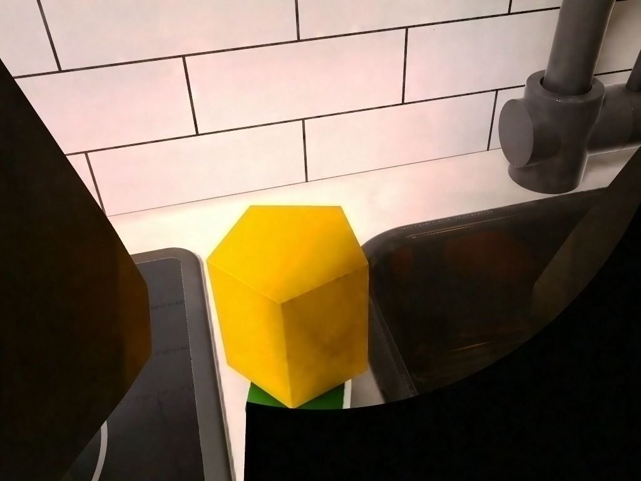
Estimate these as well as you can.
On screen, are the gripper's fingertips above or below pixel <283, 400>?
above
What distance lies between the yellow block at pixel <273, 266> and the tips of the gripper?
0.053m
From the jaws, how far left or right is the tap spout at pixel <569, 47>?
right 0.101m
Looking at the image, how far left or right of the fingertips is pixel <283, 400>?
left 0.013m
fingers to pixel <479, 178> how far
0.229m
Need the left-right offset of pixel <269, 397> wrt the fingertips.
left 0.017m
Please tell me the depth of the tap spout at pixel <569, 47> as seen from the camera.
0.264m
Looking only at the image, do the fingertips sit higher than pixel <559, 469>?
yes
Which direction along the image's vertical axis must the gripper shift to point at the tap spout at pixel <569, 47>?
up
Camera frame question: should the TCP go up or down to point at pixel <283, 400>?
down
